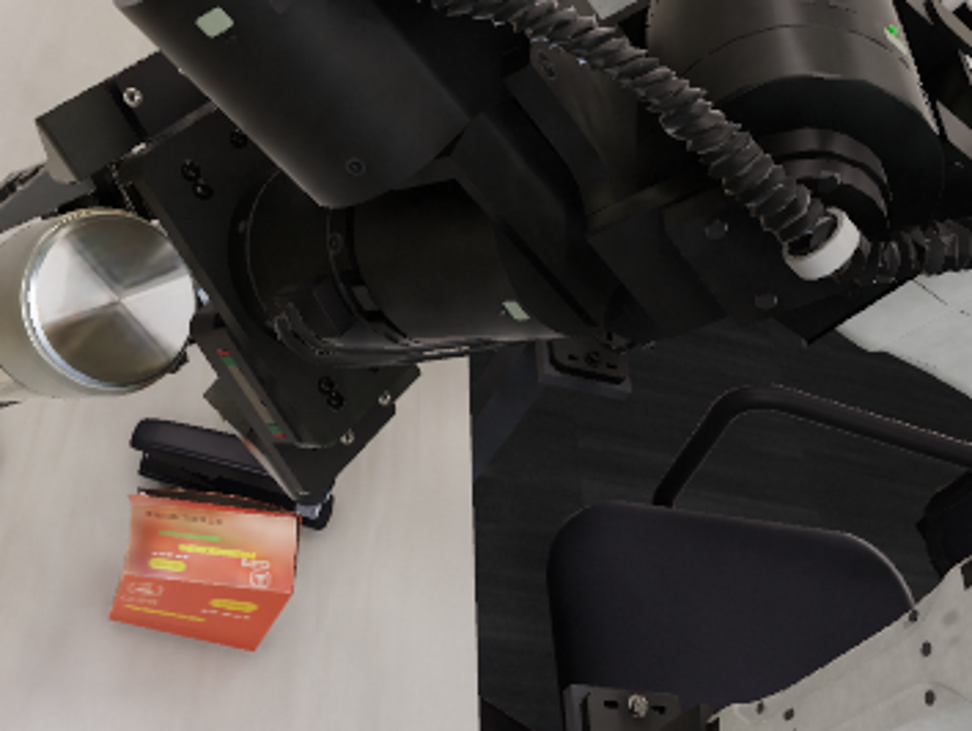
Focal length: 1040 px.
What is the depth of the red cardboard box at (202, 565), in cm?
54.4
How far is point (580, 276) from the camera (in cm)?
24.1
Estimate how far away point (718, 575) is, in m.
1.12
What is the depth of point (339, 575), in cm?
67.6
